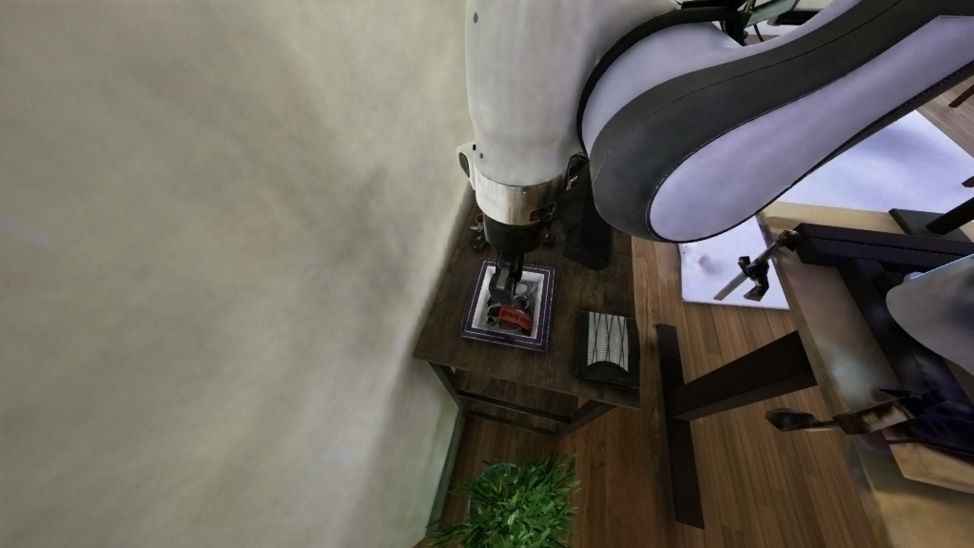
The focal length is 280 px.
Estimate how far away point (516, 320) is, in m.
0.466
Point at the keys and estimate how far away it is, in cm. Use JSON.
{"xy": [496, 313], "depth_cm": 46.8}
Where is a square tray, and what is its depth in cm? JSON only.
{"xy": [498, 336], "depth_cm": 46.1}
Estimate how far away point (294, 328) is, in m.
0.238
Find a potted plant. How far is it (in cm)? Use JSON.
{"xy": [511, 494], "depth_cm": 78.9}
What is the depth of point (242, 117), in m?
0.173
